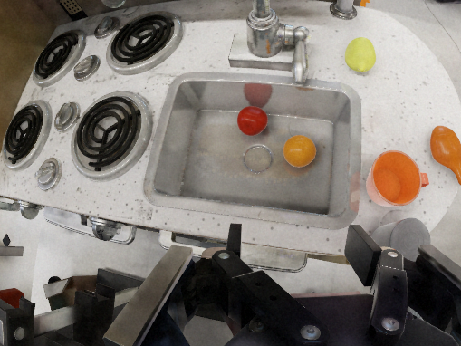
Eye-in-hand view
Grasp planning: width of the orange fruit at x=293, y=149 in cm? Just the number.
=> 4.1
What's the length of the vector from the orange-red cup at x=382, y=186 to the orange fruit at x=293, y=149 in cm? Just the number.
=> 11.8
What is the depth value of the orange fruit at x=293, y=149 in cm? Just the number.
=> 33.9
